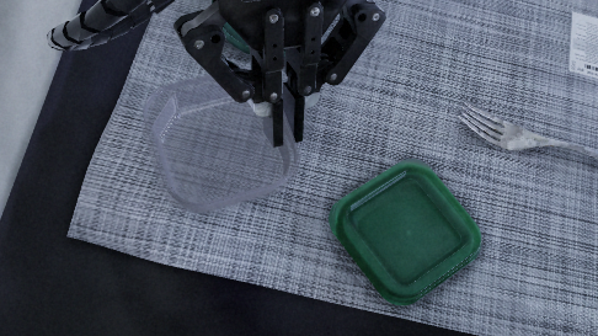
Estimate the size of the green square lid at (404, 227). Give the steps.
Physical span ≈ 8.9 cm
Endpoints: (368, 180), (445, 281)
Span in the image = sqrt((445 - 368)^2 + (281 - 180)^2) = 127 px
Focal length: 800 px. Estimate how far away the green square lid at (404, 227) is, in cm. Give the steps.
Distance = focal length * physical span / span in the image = 800 * 8.9 / 127 = 56.1 cm
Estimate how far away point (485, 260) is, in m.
0.57
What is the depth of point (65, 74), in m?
0.57
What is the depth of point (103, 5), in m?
0.31
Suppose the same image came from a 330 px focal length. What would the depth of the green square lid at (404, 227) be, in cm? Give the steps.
Distance = focal length * physical span / span in the image = 330 * 8.9 / 127 = 23.1 cm
